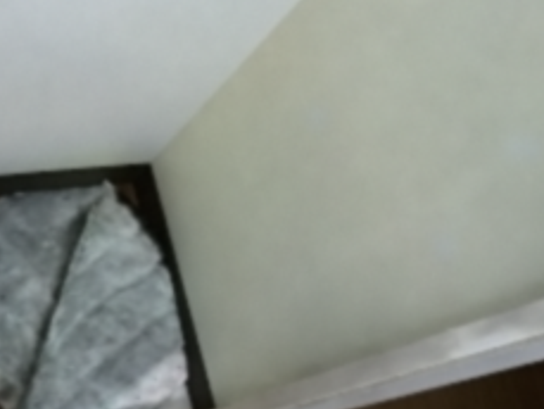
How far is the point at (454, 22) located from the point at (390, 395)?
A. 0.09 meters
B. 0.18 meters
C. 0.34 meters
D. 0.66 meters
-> D
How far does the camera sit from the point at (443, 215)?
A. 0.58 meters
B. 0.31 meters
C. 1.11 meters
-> C
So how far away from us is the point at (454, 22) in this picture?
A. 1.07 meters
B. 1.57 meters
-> A
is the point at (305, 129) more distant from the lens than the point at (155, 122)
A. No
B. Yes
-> A
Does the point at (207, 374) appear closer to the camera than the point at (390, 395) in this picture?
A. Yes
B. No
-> B
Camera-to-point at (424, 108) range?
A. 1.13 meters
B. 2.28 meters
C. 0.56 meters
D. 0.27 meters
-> A
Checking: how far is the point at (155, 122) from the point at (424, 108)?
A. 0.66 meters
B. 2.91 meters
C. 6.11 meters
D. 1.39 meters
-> A
